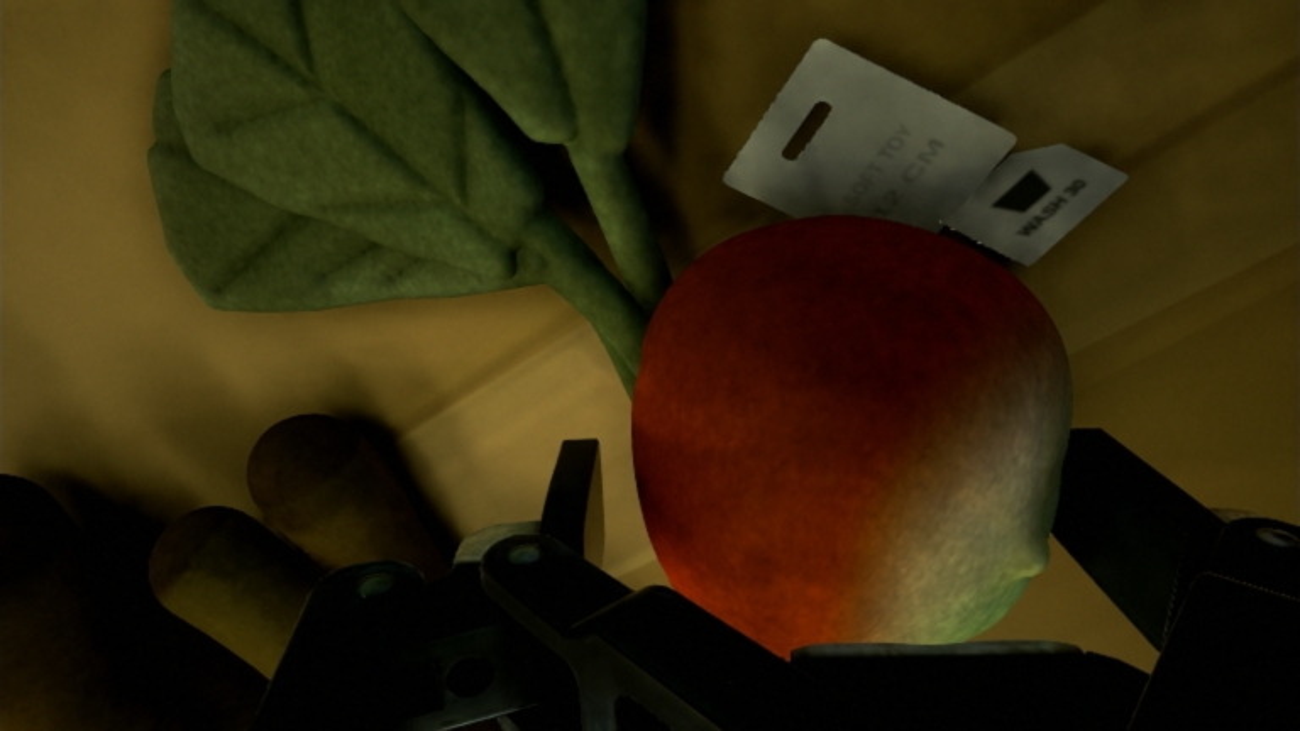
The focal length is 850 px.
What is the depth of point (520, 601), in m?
0.104
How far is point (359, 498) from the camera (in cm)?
18.9
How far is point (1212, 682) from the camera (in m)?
0.081
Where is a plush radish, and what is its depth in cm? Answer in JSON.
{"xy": [918, 444], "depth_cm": 13.1}
